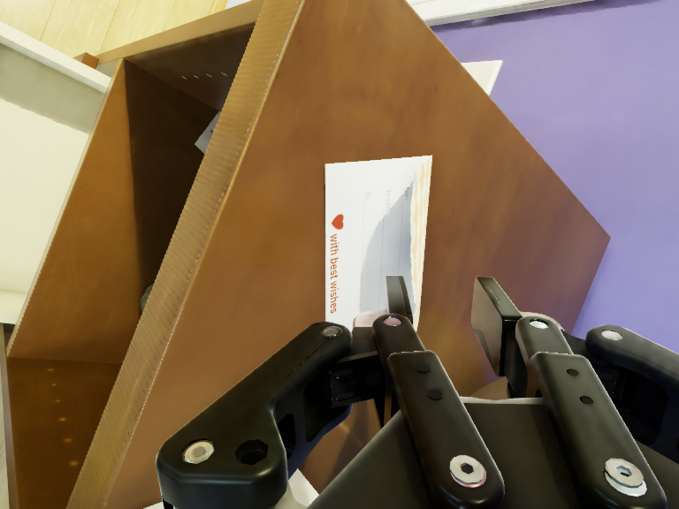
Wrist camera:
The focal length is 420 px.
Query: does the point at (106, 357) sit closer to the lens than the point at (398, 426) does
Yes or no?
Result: no
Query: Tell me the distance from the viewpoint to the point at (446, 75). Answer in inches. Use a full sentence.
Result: Looking through the camera, the point at (446, 75) is about 8.1 in away.
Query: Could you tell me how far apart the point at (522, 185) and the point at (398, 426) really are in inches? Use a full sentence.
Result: The Euclidean distance from the point at (522, 185) to the point at (398, 426) measures 9.4 in.
